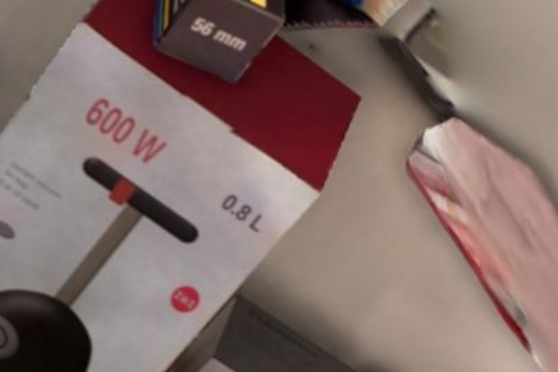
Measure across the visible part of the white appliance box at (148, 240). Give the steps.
Actual size ≈ 19.1 cm
Edge pixels: (1, 133), (228, 299)
Size in pixels = √((228 - 1)² + (299 - 133)²) = 281 px
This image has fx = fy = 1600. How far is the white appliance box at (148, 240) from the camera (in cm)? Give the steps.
Distance from the camera = focal length × actual size / size in pixels = 1600 × 19.1 / 281 = 108.8 cm
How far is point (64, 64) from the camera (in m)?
1.03
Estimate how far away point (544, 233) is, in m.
1.16
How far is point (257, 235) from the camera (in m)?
1.07
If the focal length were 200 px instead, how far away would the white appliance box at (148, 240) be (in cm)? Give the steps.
Distance from the camera = focal length × actual size / size in pixels = 200 × 19.1 / 281 = 13.6 cm
